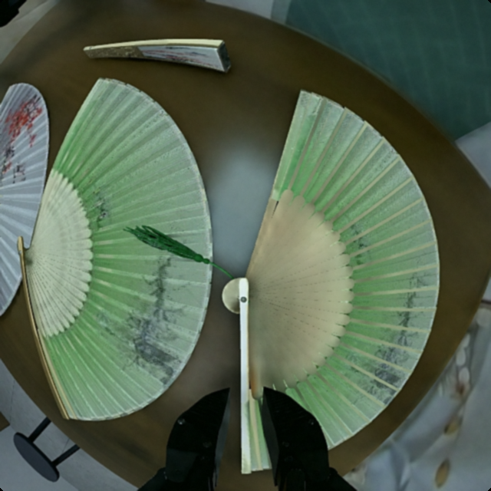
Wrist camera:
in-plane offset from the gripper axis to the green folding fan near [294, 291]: 4 cm right; 7 cm up
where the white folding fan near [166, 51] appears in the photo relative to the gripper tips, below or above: Above
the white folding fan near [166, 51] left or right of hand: Left
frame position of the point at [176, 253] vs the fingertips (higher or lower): Higher
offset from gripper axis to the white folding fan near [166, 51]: 8 cm left; 30 cm up
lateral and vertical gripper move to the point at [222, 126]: 2 cm left; 21 cm up
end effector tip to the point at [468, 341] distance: 27 cm
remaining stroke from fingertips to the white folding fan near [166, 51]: 3 cm
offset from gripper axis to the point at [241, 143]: 0 cm left; 19 cm up
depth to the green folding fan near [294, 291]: 18 cm
